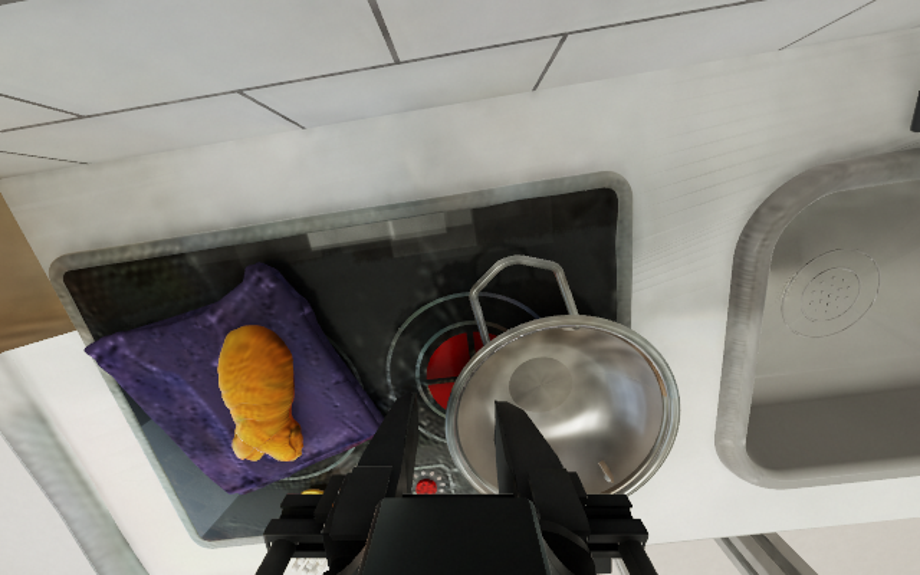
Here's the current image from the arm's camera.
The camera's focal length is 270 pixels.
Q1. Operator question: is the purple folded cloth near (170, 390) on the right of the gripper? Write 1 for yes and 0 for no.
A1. 0

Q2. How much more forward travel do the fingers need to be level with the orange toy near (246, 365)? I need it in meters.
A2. 0.005

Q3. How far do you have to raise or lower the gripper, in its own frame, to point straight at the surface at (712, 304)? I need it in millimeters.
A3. up 39

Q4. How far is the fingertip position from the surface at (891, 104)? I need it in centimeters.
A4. 22.3

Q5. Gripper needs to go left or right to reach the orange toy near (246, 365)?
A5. left

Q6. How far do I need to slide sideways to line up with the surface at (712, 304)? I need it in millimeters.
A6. right 127

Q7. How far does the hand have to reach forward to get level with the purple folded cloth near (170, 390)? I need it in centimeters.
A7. 1.7

